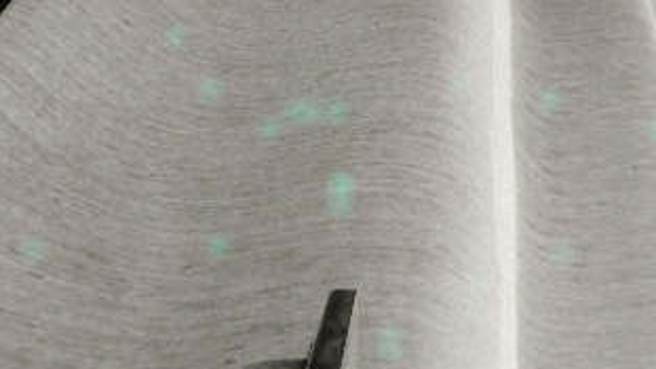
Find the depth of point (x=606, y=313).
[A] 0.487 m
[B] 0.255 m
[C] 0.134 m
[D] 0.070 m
A
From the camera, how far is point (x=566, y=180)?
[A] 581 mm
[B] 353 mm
A
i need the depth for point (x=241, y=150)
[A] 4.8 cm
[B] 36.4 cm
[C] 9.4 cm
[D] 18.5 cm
B
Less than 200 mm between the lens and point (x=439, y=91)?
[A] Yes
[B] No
B
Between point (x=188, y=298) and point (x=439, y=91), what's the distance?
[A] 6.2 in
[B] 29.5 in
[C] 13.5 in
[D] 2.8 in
A
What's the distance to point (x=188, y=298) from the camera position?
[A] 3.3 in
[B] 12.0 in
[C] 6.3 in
B
